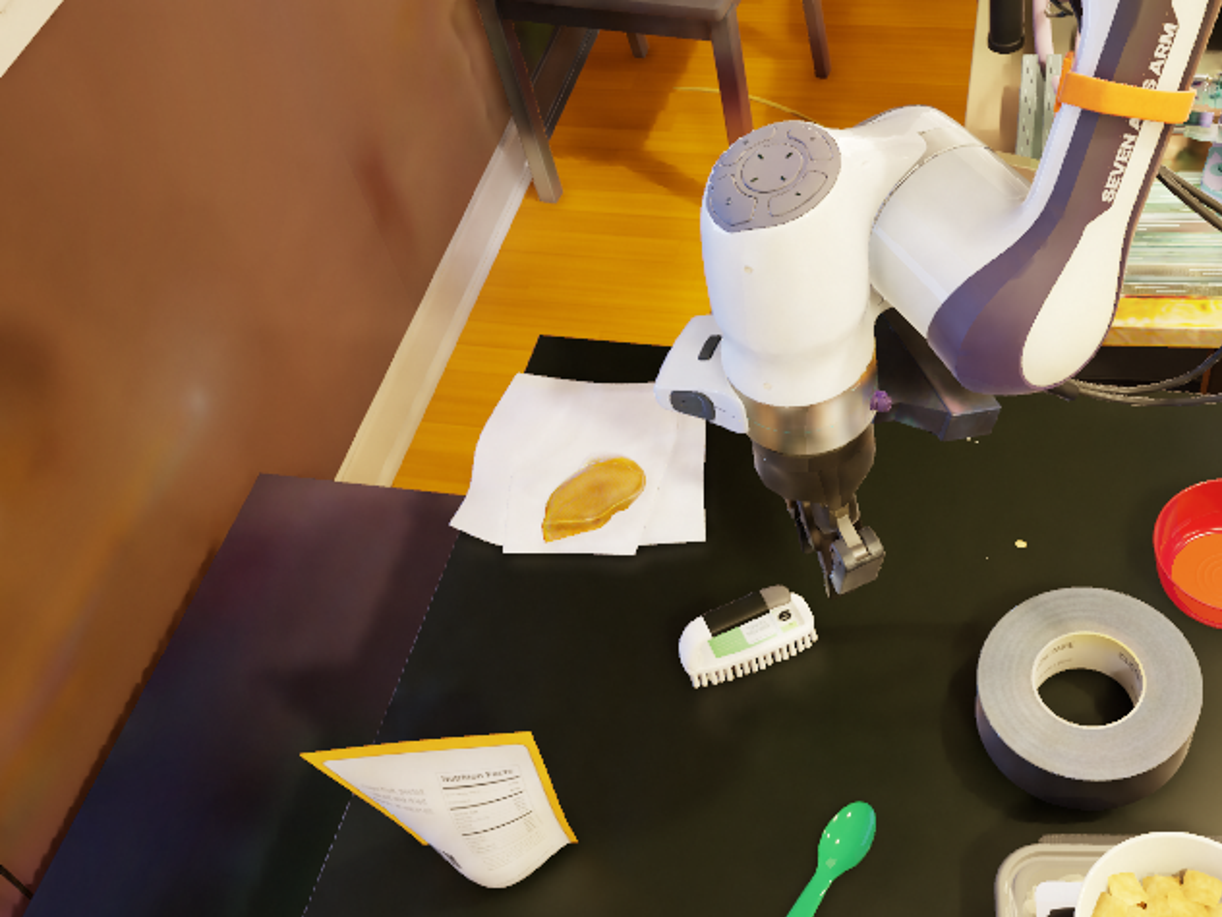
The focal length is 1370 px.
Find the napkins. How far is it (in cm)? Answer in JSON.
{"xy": [565, 414], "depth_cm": 121.9}
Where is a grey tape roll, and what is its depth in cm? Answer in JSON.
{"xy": [1159, 747], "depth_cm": 92.3}
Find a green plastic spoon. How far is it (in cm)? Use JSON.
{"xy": [851, 825], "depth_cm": 96.8}
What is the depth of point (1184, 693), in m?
0.94
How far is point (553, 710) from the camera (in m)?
1.06
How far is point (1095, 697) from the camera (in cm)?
100.5
